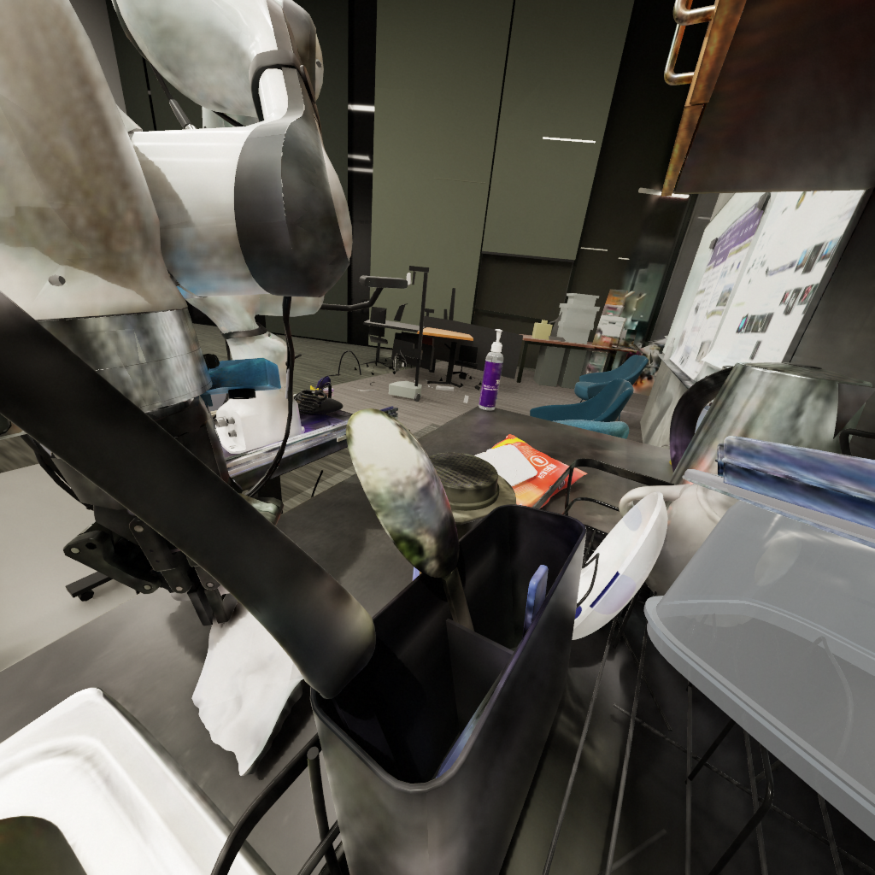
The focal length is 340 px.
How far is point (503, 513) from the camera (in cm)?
21.9
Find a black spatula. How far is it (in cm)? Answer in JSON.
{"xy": [330, 630], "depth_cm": 9.8}
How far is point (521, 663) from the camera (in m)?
0.116
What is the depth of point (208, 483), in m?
0.075
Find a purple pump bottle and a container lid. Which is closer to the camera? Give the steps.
Purple pump bottle: pixel (492, 380), depth ≈ 90.5 cm
Container lid: pixel (770, 476), depth ≈ 14.8 cm
Depths: 14.8 < 90.5
Answer: container lid
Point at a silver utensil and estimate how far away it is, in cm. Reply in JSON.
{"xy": [398, 501], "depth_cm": 13.7}
